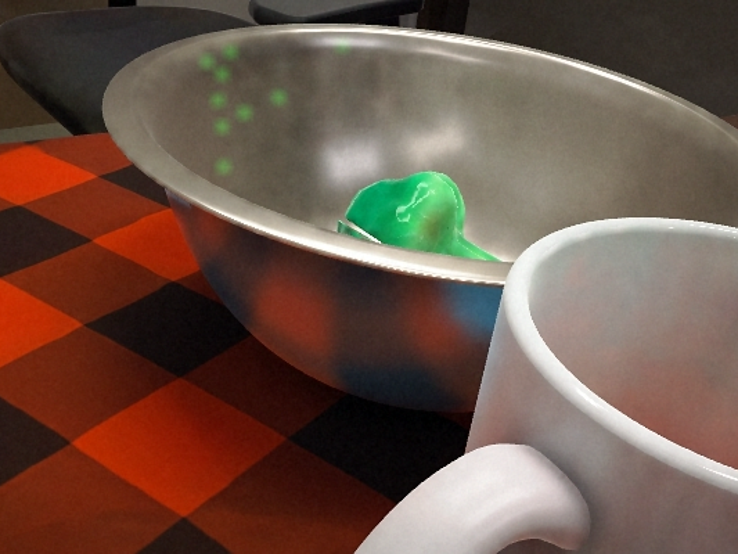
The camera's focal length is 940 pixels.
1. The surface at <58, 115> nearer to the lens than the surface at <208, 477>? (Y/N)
N.
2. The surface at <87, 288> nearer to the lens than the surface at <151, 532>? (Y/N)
N.
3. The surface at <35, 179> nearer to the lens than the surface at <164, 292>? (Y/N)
N.
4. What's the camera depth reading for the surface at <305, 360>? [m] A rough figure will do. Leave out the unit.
0.25
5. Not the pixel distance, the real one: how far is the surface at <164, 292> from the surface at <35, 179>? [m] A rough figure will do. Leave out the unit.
0.10
